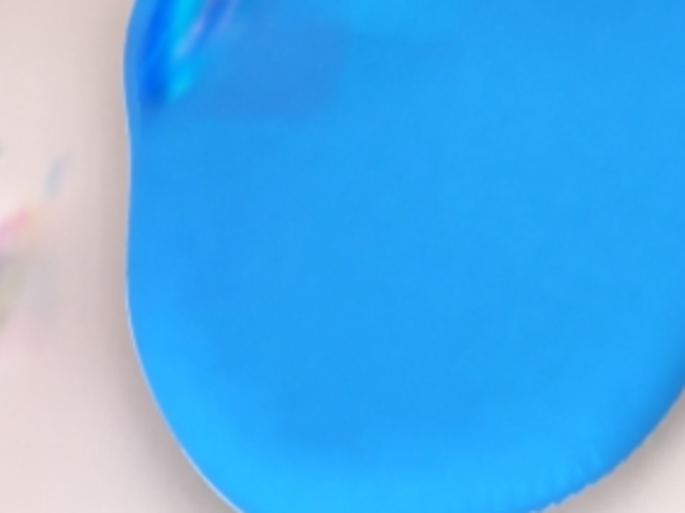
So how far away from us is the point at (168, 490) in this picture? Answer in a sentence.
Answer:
In camera coordinates, the point at (168, 490) has a depth of 41.6 centimeters.
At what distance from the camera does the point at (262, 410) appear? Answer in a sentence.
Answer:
The camera sees the point at (262, 410) at a depth of 39.8 centimeters.
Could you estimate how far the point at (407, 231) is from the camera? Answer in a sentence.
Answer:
The point at (407, 231) lies at roughly 41.3 centimeters from the camera.
